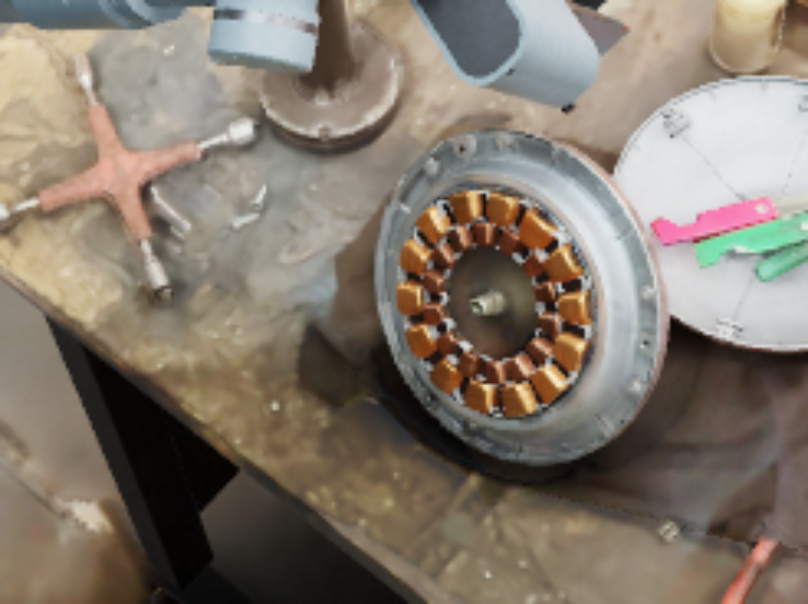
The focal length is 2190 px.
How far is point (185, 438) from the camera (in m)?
2.06
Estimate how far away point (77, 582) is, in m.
2.25
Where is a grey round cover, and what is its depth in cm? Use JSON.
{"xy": [691, 178], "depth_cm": 143.0}
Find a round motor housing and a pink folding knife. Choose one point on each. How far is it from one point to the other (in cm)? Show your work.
Round motor housing: pixel (507, 323), depth ≈ 132.1 cm
Pink folding knife: pixel (766, 208), depth ≈ 139.9 cm
Gap across the image ≈ 18.8 cm
Depth gap = 139.9 - 132.1 = 7.8 cm
Total distance = sqrt(gap across the image^2 + depth gap^2) = sqrt(18.8^2 + 7.8^2) = 20.4 cm
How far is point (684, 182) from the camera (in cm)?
142.9
